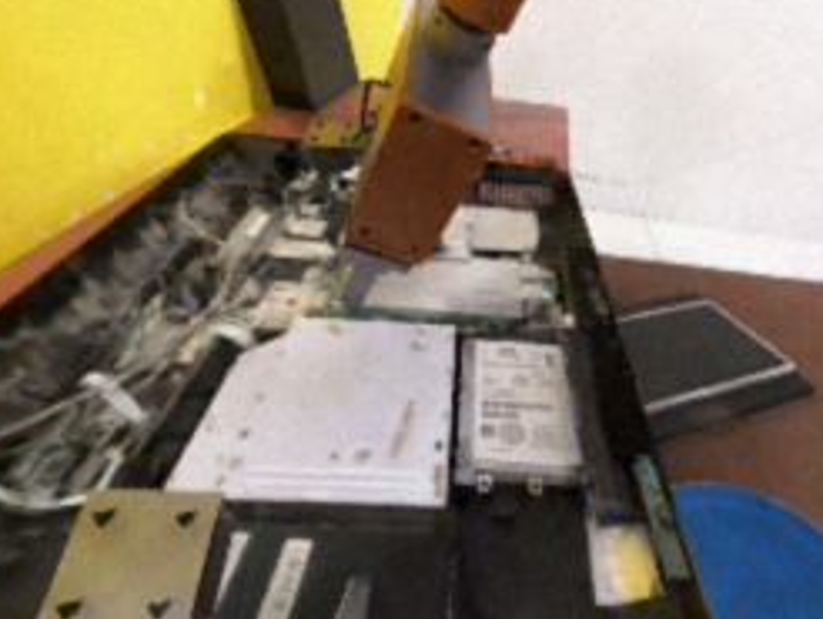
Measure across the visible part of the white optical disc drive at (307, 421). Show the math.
Physical span ≈ 12.8 cm
Edge pixels: (204, 416), (451, 429)
Span in pixels = √((451 − 204)² + (429 − 416)²) = 247 px
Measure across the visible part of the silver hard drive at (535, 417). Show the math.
Physical span ≈ 6.8 cm
Edge pixels: (458, 413), (578, 420)
Span in pixels = √((578 − 458)² + (420 − 413)²) = 120 px
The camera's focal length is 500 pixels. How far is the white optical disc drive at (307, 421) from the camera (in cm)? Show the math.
Depth = focal length × physical span / span in pixels = 500 × 12.8 / 247 = 25.9 cm
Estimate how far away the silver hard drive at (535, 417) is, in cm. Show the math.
Depth = focal length × physical span / span in pixels = 500 × 6.8 / 120 = 28.3 cm
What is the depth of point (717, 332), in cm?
114.4
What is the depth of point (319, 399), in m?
0.276
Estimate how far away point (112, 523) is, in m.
0.103
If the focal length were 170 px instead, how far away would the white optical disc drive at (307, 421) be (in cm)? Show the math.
Depth = focal length × physical span / span in pixels = 170 × 12.8 / 247 = 8.8 cm
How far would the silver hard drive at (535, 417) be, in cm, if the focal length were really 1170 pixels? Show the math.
Depth = focal length × physical span / span in pixels = 1170 × 6.8 / 120 = 66.3 cm
